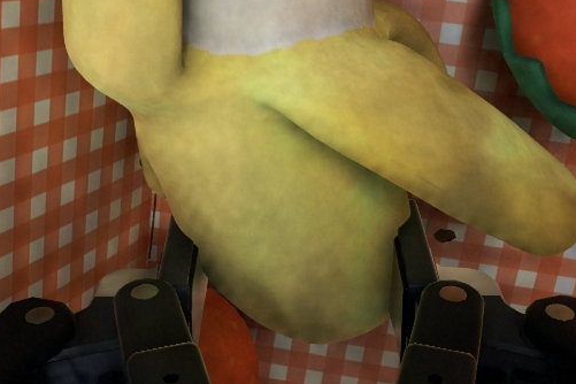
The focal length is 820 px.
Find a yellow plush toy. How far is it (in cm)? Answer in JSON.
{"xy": [258, 91], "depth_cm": 14.8}
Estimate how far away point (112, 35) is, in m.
0.140
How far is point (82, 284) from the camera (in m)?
0.203
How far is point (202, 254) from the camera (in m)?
0.175
